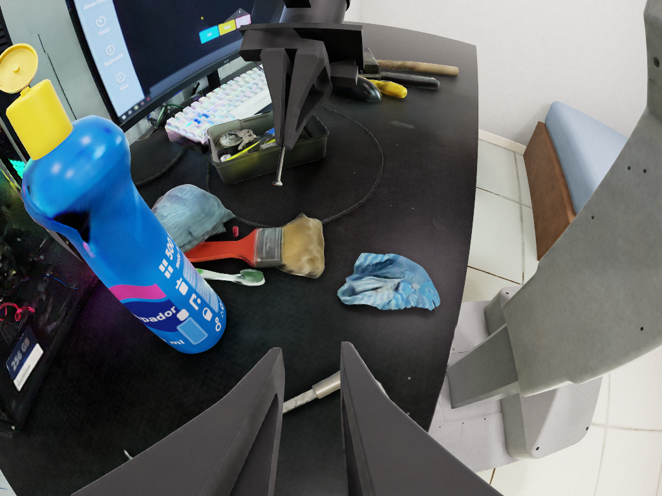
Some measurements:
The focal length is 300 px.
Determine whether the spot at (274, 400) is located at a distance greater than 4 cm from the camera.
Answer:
yes
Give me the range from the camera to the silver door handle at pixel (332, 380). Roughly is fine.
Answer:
22 cm
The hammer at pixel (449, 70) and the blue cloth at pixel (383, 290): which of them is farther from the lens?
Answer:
the hammer
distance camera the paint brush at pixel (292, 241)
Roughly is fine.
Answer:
30 cm
